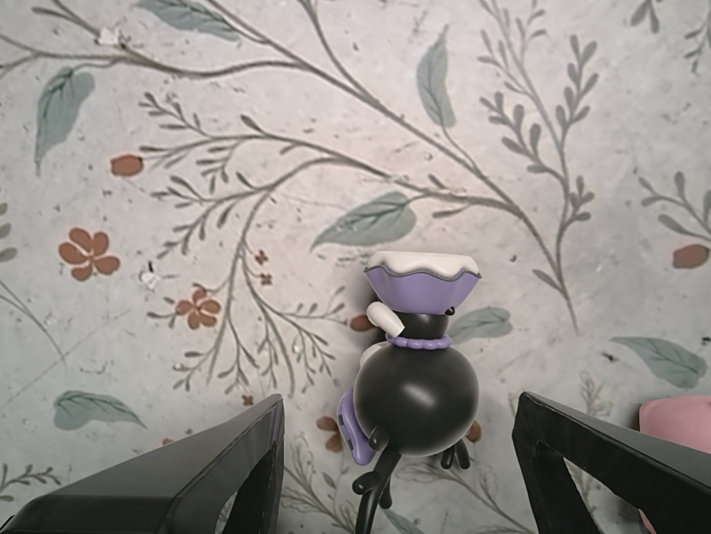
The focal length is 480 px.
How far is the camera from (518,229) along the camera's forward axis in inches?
5.58

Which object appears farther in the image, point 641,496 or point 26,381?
point 26,381

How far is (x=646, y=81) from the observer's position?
13.6cm

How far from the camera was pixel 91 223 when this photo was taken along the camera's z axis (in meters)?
0.141

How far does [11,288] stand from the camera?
0.143m

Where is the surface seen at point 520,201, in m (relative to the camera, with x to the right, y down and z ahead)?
(0.049, -0.019, 0.141)

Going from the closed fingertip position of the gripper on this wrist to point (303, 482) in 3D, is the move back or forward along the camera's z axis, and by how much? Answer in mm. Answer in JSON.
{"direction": "forward", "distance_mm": 21}

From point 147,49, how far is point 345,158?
6.3 centimetres

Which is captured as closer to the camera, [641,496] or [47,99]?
[641,496]

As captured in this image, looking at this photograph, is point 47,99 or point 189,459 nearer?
point 189,459

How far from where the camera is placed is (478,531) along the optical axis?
15.7 cm

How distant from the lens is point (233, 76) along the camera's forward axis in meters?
0.135

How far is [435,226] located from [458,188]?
0.013 m

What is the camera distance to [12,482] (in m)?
0.153

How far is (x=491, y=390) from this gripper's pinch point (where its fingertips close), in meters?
0.035

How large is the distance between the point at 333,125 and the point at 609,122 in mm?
79

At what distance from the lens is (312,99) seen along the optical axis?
13.6 centimetres

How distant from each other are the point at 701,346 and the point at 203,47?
173 mm

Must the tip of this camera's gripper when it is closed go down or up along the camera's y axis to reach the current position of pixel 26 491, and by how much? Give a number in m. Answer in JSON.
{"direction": "down", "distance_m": 0.030}

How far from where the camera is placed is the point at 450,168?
0.139 meters

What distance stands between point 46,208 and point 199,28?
0.069 m

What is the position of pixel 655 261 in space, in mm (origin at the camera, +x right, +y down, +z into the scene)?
(90, -2, 144)

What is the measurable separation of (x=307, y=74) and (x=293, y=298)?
65mm

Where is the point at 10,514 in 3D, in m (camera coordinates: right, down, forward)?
(-0.112, 0.080, 0.155)

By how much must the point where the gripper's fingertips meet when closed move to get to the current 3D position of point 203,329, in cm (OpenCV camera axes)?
(-5.9, -2.3, 1.3)
